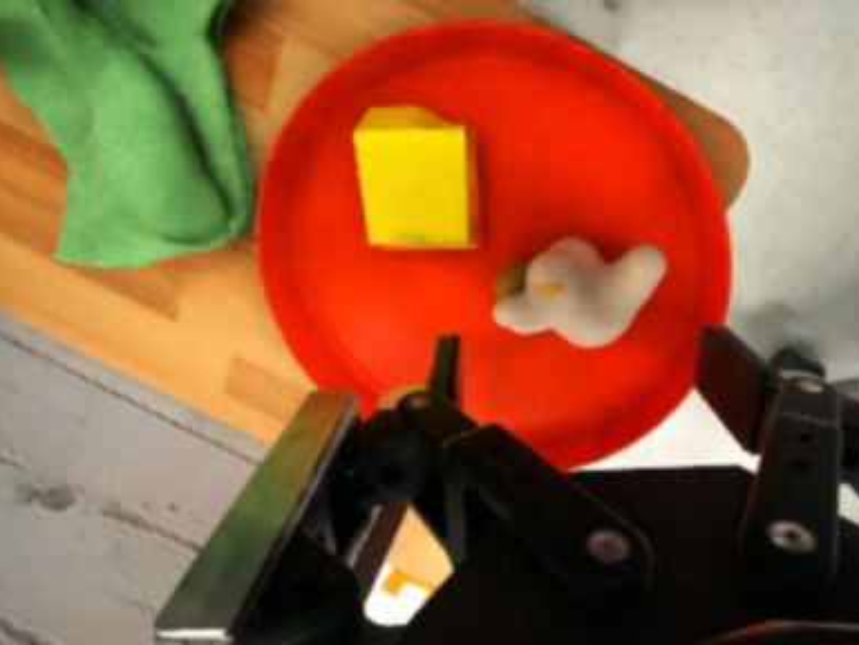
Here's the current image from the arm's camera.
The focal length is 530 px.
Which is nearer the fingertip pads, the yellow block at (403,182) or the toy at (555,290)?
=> the toy
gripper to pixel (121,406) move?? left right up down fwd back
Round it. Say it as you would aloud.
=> twenty-two centimetres left, seven centimetres down, nine centimetres forward
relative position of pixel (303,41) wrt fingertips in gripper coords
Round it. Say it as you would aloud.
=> ten centimetres left, nine centimetres up, seven centimetres forward
